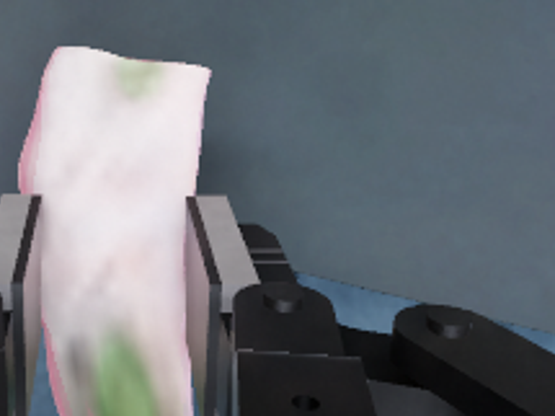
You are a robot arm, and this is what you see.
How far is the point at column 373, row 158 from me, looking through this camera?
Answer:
21.1 cm
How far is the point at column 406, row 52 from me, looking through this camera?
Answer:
21.2 cm
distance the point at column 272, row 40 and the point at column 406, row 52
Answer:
2.9 cm
